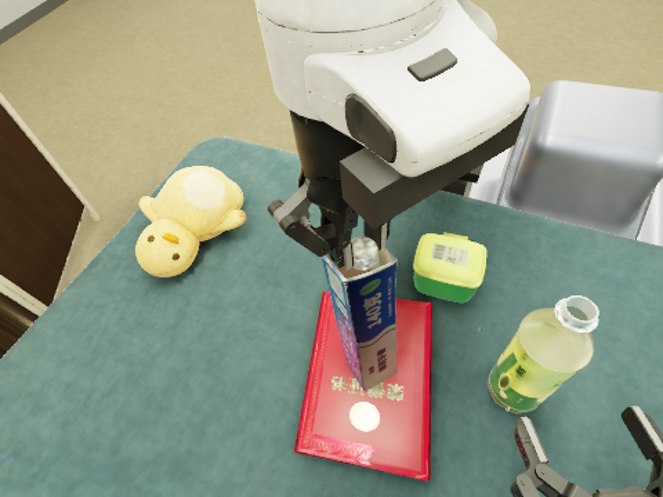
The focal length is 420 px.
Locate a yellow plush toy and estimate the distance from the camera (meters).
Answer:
(170,236), 0.607 meters

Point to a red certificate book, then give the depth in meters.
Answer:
(398, 431), 0.509 meters

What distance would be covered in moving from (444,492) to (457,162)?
0.423 m

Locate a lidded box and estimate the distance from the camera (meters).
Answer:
(453, 274), 0.561 meters

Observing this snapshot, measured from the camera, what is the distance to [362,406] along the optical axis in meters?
0.527

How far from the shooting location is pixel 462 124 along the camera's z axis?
0.537 feet

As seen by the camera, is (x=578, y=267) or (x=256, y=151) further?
(x=256, y=151)

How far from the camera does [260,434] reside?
0.526m

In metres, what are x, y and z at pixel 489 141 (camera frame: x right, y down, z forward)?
(0.074, -0.051, 0.202)

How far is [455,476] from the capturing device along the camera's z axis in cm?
49.1

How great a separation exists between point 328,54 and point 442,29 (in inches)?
2.03

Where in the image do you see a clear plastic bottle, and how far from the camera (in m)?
(529,370), 0.426 m

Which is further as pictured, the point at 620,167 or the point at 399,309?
the point at 620,167

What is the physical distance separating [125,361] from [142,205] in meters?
0.260

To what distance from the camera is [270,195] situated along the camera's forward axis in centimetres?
75.8

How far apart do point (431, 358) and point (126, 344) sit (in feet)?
1.435

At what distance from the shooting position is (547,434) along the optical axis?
0.511m

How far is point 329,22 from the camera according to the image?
16.1cm

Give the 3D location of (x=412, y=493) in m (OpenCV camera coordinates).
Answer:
(0.087, 0.269, 0.484)

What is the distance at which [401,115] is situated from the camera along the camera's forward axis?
6.38 inches
